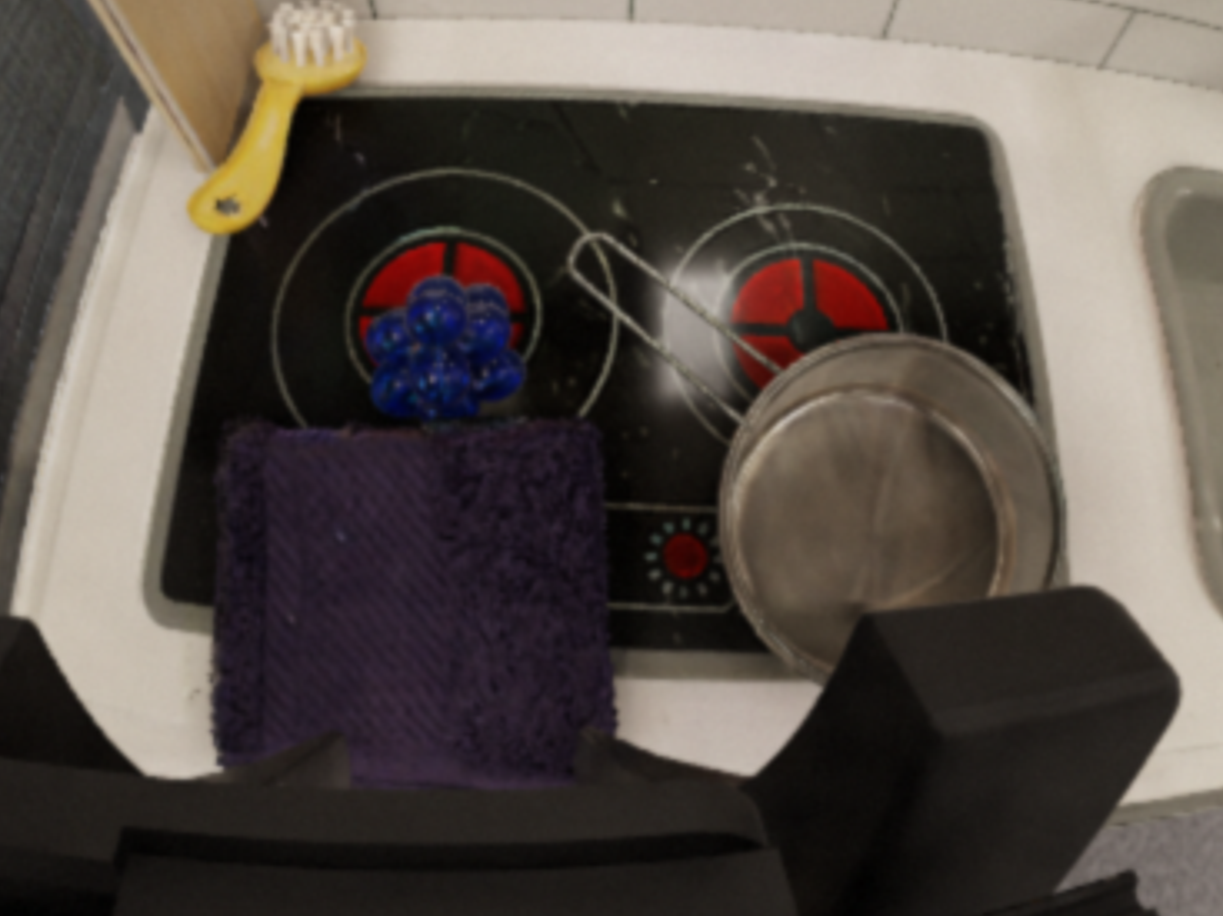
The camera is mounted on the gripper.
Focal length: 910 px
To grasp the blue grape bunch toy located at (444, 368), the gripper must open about 3.9 cm.
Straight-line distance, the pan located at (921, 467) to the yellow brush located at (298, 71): 24.3 cm.
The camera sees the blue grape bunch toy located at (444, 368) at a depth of 24.6 cm.
